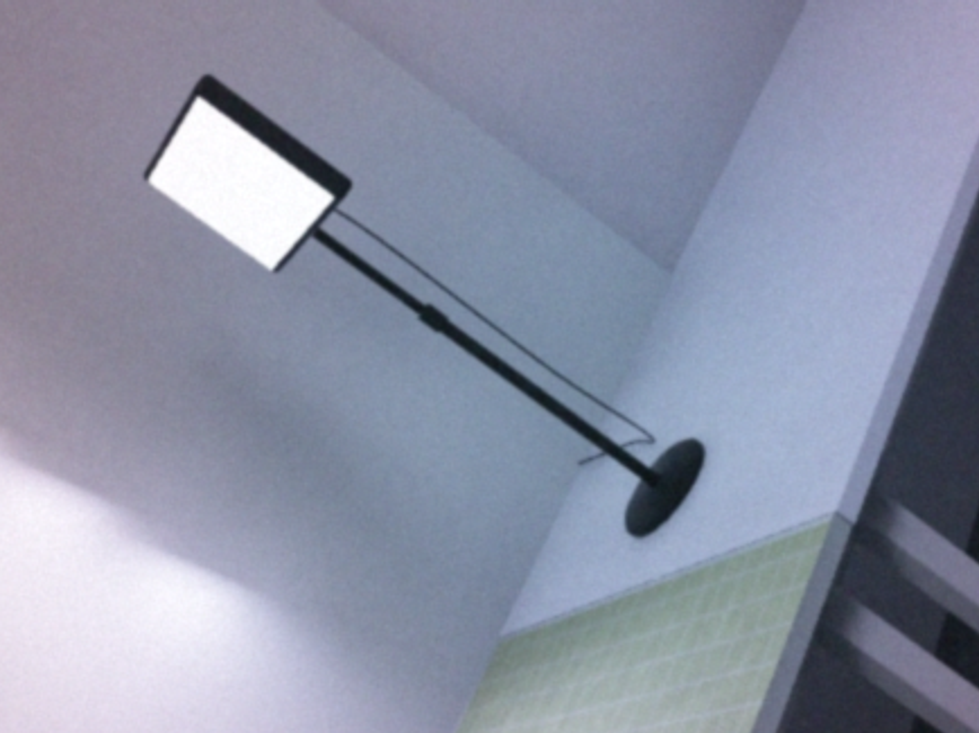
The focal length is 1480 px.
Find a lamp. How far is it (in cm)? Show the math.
Pixel: (249, 149)
Edges: (173, 124), (680, 504)
Size in pixels = √((680 - 173)² + (504 - 124)²) = 634 px
Actual size ≈ 75.6 cm
Distance = focal length × actual size / size in pixels = 1480 × 75.6 / 634 = 176.5 cm
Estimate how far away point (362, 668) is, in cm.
199.3
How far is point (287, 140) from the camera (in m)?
1.636
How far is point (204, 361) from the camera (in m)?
2.018
